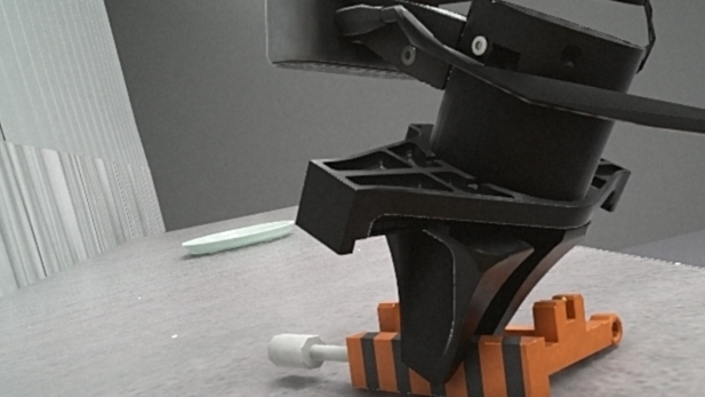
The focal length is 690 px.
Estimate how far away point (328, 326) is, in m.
0.44
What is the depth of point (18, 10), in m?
1.64
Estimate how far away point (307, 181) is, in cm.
18.7
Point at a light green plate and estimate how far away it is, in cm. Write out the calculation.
Pixel: (207, 243)
Edges: (185, 249), (292, 227)
Apparent size = sqrt((292 - 185)^2 + (249 - 227)^2) = 109 px
Physical size ≈ 17.7 cm
Depth = focal length * physical size / apparent size = 690 * 17.7 / 109 = 112.0 cm
